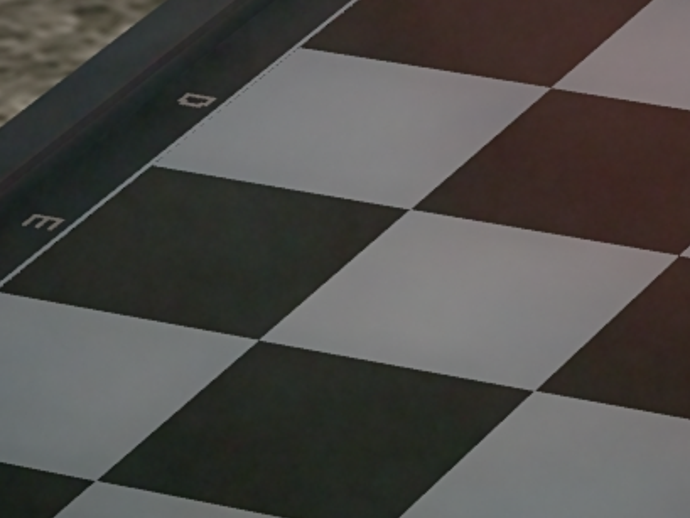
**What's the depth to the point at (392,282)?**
576 mm from the camera.

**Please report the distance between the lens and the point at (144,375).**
Close to 564 mm.

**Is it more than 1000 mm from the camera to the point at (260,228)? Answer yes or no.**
No.

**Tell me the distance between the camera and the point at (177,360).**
I'd say 566 mm.

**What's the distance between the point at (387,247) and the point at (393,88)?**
They're about 34 mm apart.

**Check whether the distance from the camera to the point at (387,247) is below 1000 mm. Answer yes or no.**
Yes.

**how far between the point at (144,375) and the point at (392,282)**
It's about 26 mm.

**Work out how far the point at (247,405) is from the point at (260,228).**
Around 34 mm, point to point.

